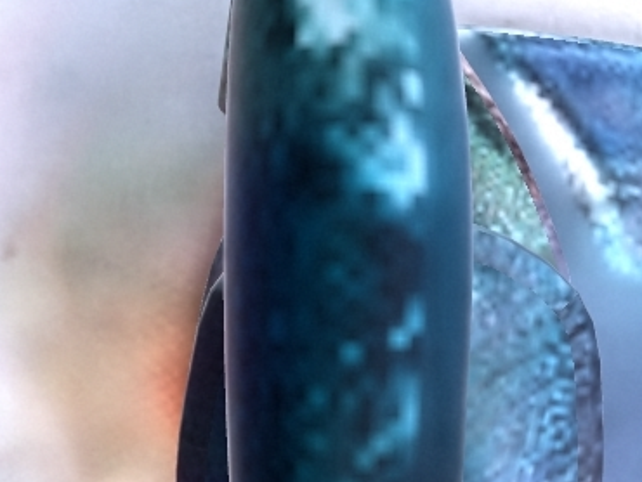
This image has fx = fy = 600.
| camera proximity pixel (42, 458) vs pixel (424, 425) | pixel (424, 425) |
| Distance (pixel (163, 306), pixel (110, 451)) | 2 inches |
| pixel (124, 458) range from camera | 8 inches |
